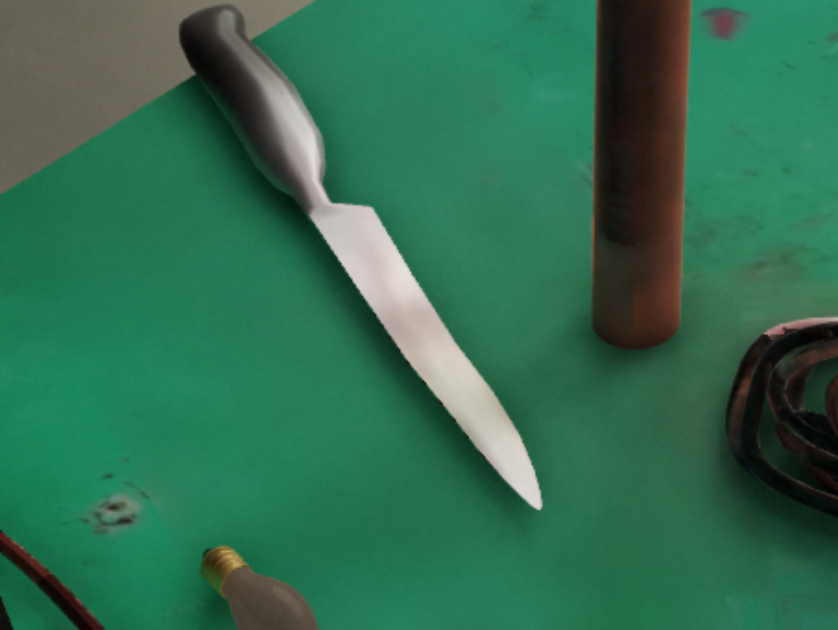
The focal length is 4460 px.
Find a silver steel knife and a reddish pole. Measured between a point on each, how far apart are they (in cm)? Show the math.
Silver steel knife: pixel (362, 250), depth ≈ 138.5 cm
Reddish pole: pixel (656, 82), depth ≈ 129.7 cm
Difference across the image ≈ 10.2 cm
Depth difference = 138.5 - 129.7 = 8.8 cm
Straight-line distance = sqrt(difference across the image^2 + depth difference^2) = sqrt(10.2^2 + 8.8^2) = 13.5 cm
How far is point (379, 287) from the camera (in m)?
1.373
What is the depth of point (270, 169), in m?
1.411
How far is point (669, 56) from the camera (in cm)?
129.3
